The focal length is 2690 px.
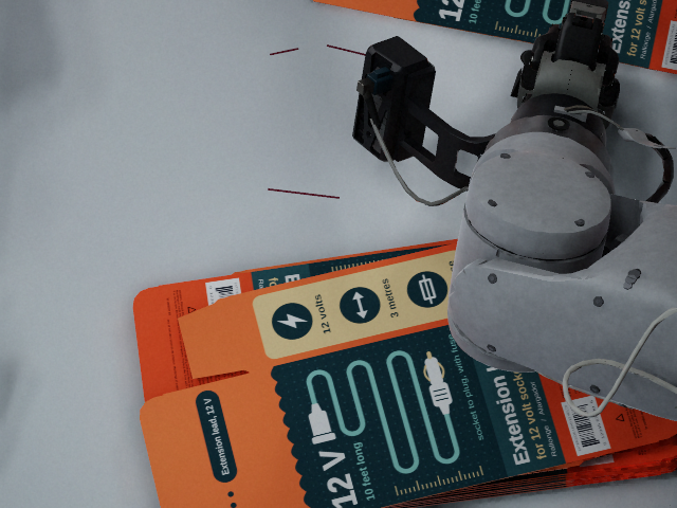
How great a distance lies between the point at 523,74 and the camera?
1.639 meters

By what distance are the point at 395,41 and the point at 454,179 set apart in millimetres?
91

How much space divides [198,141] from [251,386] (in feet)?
0.577

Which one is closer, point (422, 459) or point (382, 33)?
point (422, 459)

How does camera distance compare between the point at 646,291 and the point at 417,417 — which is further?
the point at 417,417

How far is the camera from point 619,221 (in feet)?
4.768

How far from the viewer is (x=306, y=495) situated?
5.018 ft

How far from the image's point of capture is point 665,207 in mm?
1419

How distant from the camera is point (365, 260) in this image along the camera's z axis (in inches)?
62.89

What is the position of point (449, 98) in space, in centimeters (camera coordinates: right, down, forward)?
(6.8, -9.6, 166.4)

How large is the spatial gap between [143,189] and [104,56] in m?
0.096

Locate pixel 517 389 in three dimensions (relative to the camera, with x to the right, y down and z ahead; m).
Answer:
(0.104, 0.079, 1.556)

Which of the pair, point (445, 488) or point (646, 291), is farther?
point (445, 488)

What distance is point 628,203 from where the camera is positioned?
1.443 meters

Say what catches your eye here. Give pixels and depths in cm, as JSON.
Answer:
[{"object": "flat orange box", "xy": [158, 355], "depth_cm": 157.4}]

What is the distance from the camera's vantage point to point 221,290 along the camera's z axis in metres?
1.592

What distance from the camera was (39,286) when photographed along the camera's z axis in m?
1.609

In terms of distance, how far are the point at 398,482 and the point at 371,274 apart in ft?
0.434
